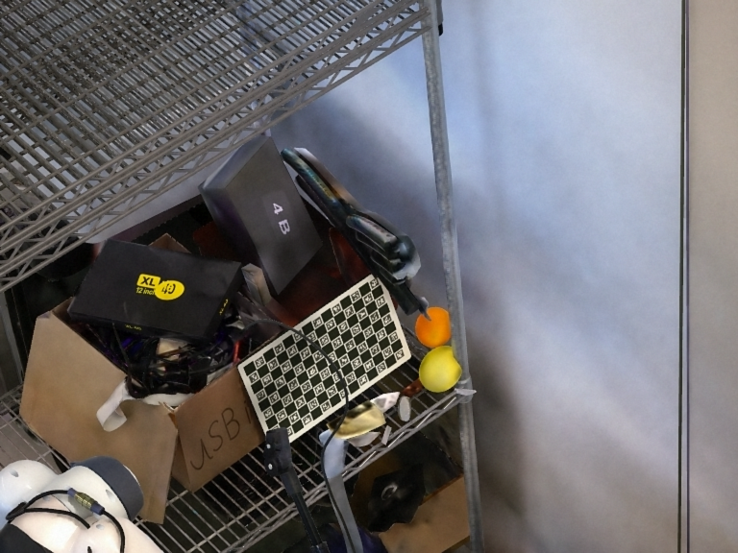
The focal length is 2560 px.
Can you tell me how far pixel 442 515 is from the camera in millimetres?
4659

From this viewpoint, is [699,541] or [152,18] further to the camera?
[699,541]

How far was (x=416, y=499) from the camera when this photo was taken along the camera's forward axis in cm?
463.1

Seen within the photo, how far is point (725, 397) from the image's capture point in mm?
3855

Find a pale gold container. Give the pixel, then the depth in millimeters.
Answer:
(357, 429), 4241 millimeters

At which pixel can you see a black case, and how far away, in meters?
(164,296), 4.169 meters

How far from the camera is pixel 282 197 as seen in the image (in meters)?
4.254

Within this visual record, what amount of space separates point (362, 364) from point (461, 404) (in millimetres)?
208

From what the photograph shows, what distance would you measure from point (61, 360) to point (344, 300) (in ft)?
1.585

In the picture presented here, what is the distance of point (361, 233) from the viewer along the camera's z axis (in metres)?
4.152

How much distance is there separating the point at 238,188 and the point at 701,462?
0.886 meters

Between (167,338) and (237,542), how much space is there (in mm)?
350

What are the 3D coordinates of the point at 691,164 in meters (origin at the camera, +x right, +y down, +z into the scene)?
(0.452, -0.157, 3.585)

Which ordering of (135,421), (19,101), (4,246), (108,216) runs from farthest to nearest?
(108,216) > (135,421) > (19,101) > (4,246)

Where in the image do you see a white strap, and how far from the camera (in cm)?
[112,411], 411.1 cm

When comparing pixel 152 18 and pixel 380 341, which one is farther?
pixel 380 341

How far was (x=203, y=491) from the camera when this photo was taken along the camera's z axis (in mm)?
4394

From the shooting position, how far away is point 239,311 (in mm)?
4269

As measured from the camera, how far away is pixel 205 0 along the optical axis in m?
3.690

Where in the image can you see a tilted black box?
(238, 206)

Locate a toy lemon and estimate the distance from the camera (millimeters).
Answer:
(442, 372), 4274 millimeters

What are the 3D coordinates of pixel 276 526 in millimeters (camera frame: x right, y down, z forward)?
(-151, 409, 4182)
